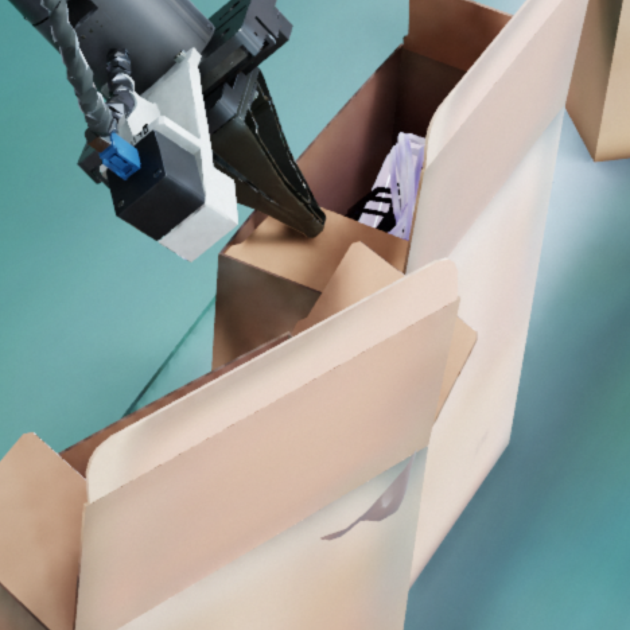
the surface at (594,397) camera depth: 1.5 m.
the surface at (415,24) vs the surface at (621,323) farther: The surface at (621,323).
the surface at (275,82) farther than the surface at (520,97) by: 0.5 m.
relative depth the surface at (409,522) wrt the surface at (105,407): -0.3 m.
